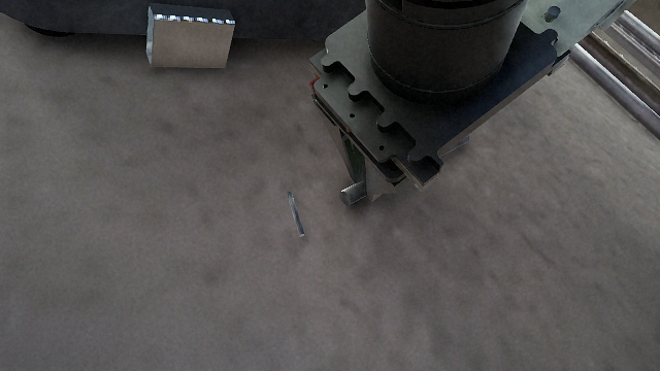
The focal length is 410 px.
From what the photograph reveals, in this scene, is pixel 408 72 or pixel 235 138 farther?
pixel 235 138

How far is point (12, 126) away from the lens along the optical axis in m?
0.211

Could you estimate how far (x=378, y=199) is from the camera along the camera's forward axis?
0.276 m

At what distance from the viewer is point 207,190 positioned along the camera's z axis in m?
0.231

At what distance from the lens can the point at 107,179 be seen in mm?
212

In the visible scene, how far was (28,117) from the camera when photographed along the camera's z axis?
21.7cm

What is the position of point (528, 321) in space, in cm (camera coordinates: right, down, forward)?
(12.5, 8.5, 26.0)

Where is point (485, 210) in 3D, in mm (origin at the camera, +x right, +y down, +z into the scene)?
(116, 19, 310)

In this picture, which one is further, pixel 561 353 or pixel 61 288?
pixel 561 353

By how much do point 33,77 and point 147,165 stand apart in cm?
8.4

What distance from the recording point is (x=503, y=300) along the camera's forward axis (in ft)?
0.861

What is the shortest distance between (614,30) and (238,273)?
72.1 centimetres

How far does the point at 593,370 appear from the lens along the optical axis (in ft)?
0.836

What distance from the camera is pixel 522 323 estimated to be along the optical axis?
25.7 centimetres

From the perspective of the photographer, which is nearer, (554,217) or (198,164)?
(198,164)

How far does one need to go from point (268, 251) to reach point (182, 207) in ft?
0.168

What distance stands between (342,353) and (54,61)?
0.235 metres
